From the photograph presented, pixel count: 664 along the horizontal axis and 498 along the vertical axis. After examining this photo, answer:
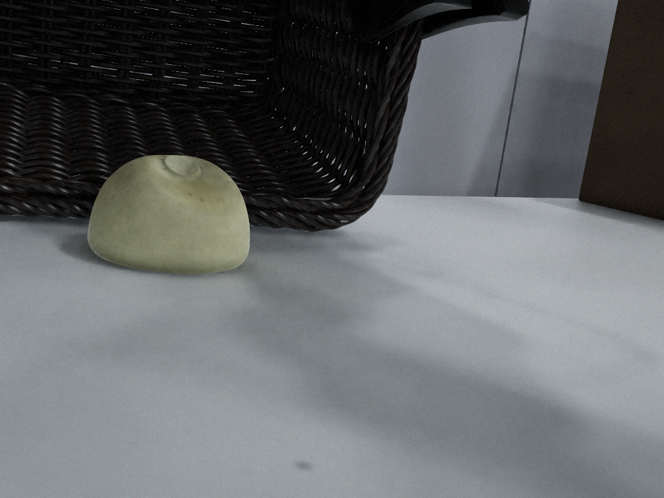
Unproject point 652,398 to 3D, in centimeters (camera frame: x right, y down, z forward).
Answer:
(9.4, 4.4, 23.5)

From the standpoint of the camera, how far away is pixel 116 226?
0.979 ft

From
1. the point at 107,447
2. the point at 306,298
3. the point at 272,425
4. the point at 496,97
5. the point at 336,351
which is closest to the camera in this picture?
the point at 107,447

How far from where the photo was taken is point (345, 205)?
1.362 feet

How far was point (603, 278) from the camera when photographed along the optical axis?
0.399 meters

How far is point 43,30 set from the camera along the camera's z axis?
16.44 inches

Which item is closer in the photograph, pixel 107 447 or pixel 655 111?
pixel 107 447

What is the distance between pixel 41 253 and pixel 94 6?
179mm

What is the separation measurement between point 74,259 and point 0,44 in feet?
0.561

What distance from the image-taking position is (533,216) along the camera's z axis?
58.9 centimetres

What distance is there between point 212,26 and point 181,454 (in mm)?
340

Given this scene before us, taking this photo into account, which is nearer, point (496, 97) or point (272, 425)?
point (272, 425)

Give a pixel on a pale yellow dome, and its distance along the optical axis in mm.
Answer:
[207,226], 301 mm

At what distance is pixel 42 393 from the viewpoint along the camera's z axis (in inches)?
7.23

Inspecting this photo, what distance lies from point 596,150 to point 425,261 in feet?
1.297

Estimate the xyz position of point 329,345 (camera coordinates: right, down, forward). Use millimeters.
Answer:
(-1, 29, 243)

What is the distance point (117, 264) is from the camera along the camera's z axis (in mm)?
303

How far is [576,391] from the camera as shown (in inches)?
9.16
